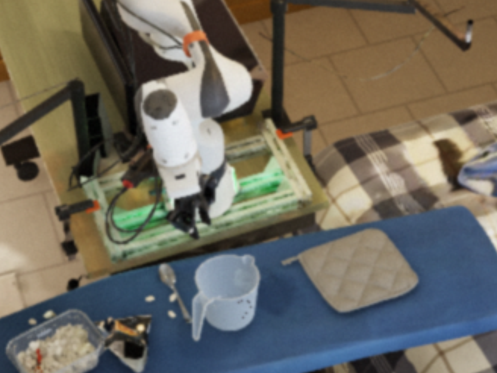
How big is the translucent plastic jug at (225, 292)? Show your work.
Actual size ≈ 16.0 cm
Edge pixels: (225, 254), (225, 330)
Apparent size = 330 - 254 = 76 px
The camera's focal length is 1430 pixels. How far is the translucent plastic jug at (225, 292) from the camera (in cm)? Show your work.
Distance from the camera = focal length * actual size / apparent size = 1430 * 16.0 / 76 = 301.1 cm
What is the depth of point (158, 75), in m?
3.510
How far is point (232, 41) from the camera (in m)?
3.552
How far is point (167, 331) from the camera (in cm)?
306.5
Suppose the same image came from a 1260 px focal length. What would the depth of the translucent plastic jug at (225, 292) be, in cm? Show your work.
Distance from the camera = focal length * actual size / apparent size = 1260 * 16.0 / 76 = 265.3 cm
